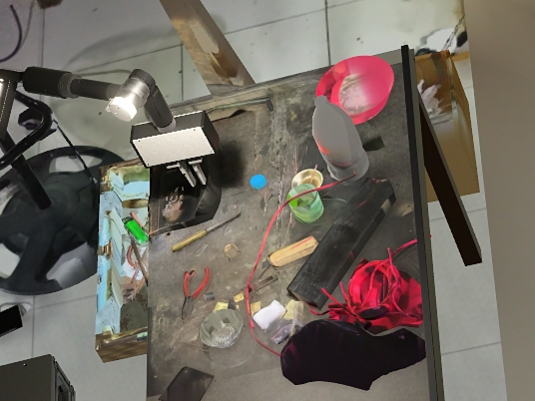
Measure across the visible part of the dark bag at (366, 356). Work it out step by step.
Real size ≈ 27.0 cm
Edges: (282, 349), (422, 361)
Size in pixels = √((422 − 282)² + (361 − 349)²) = 141 px
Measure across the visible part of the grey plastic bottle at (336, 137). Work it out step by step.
Real size ≈ 8.0 cm
Edges: (318, 146), (356, 129)
Size in pixels = √((356 − 318)² + (146 − 129)²) = 42 px
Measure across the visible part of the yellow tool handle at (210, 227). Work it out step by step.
Real size ≈ 15.7 cm
Edges: (171, 250), (240, 211)
Size in pixels = √((240 − 171)² + (250 − 211)²) = 79 px
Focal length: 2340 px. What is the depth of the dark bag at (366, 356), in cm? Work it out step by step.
Depth = focal length × real size ÷ size in pixels = 2340 × 27.0 ÷ 141 = 448.1 cm
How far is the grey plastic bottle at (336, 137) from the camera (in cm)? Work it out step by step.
Depth = focal length × real size ÷ size in pixels = 2340 × 8.0 ÷ 42 = 445.7 cm
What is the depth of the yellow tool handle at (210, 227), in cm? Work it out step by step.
Depth = focal length × real size ÷ size in pixels = 2340 × 15.7 ÷ 79 = 465.0 cm
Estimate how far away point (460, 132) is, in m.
5.276
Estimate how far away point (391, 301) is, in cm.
436.0
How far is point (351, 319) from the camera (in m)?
4.401
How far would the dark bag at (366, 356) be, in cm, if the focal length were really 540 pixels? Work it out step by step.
Depth = focal length × real size ÷ size in pixels = 540 × 27.0 ÷ 141 = 103.4 cm
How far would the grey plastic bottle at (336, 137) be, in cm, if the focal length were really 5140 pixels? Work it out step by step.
Depth = focal length × real size ÷ size in pixels = 5140 × 8.0 ÷ 42 = 979.0 cm
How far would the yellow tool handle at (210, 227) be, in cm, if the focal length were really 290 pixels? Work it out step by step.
Depth = focal length × real size ÷ size in pixels = 290 × 15.7 ÷ 79 = 57.6 cm
